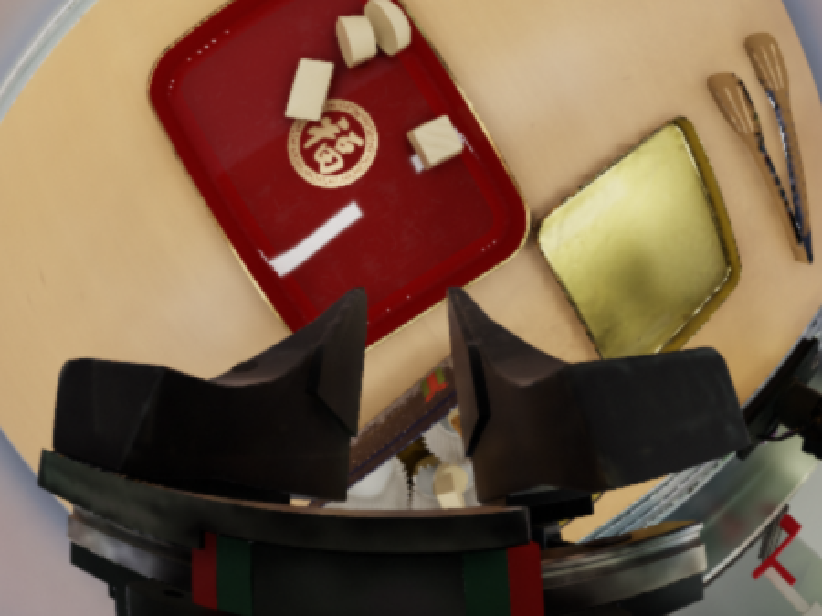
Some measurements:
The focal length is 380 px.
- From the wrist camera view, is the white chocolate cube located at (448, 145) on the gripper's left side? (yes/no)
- No.
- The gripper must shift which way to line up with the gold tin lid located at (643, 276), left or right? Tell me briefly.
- Going by the photo, right.
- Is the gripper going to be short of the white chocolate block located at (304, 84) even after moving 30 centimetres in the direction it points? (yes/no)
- No.
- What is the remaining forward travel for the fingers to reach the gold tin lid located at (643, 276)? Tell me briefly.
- 7.2 centimetres forward.
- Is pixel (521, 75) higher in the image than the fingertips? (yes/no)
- Yes.
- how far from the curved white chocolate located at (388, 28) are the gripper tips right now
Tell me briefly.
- About 15.7 centimetres straight-line.
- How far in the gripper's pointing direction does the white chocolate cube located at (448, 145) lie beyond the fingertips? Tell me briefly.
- Around 10.7 centimetres forward.
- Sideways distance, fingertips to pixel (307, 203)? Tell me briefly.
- Maybe 6.4 centimetres left.
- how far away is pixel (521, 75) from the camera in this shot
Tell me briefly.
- 22.6 centimetres from the camera.
